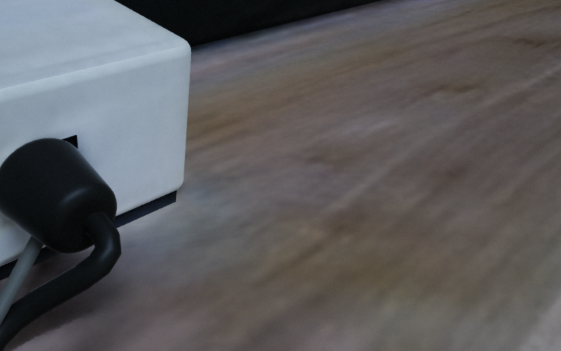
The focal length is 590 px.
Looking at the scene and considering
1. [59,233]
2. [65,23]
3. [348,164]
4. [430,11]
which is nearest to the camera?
[59,233]

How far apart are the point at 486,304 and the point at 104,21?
119 millimetres

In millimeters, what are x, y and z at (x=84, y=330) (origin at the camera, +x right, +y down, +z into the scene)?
(-42, 33, 126)

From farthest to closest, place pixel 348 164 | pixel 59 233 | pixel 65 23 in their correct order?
pixel 348 164 → pixel 65 23 → pixel 59 233

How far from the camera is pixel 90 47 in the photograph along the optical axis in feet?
0.421

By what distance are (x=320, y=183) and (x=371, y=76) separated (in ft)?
0.291

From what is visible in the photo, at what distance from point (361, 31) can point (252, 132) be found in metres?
0.123

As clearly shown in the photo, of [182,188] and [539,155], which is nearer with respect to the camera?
[182,188]

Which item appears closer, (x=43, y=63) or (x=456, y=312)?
(x=43, y=63)

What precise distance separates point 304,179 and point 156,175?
52 mm

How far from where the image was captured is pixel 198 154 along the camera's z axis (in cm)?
18.7

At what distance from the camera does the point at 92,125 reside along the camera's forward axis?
129mm

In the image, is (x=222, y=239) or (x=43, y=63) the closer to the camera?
(x=43, y=63)

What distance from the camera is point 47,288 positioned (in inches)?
4.39

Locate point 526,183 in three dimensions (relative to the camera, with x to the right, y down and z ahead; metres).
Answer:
(0.085, 0.003, 0.206)

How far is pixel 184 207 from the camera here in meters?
0.165

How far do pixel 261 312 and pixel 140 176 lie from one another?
4.5 cm

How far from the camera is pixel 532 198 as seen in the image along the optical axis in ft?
0.653

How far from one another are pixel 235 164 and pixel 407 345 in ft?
0.257

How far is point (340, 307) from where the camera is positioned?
144 millimetres

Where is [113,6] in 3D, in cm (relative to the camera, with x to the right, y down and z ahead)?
(-4.3, -4.3, 15.1)

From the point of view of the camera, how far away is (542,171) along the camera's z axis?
214 mm

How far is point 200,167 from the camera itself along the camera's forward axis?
0.596ft
